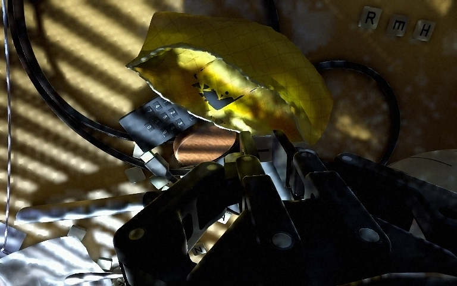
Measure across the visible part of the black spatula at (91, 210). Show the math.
Physical size ≈ 2.0 cm
Opposite edges: (90, 200), (92, 217)
Size in the image = √((92 − 90)² + (217 − 200)²) = 17 px
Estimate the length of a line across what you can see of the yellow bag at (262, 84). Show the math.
Physical size ≈ 19.0 cm
Opposite edges: (147, 32), (330, 116)
Size in the image = √((330 − 147)² + (116 − 32)²) = 201 px
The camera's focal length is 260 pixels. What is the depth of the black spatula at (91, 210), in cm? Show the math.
Distance from the camera = focal length × physical size ÷ size in the image = 260 × 2.0 ÷ 17 = 30.6 cm
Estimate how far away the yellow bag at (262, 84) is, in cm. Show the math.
Distance from the camera = focal length × physical size ÷ size in the image = 260 × 19.0 ÷ 201 = 24.6 cm
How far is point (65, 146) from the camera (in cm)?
28.9
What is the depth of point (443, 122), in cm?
31.9
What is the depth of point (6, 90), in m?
0.260
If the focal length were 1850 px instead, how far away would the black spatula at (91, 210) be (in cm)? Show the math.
Distance from the camera = focal length × physical size ÷ size in the image = 1850 × 2.0 ÷ 17 = 217.6 cm
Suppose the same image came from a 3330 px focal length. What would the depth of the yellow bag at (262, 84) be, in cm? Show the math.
Distance from the camera = focal length × physical size ÷ size in the image = 3330 × 19.0 ÷ 201 = 314.8 cm
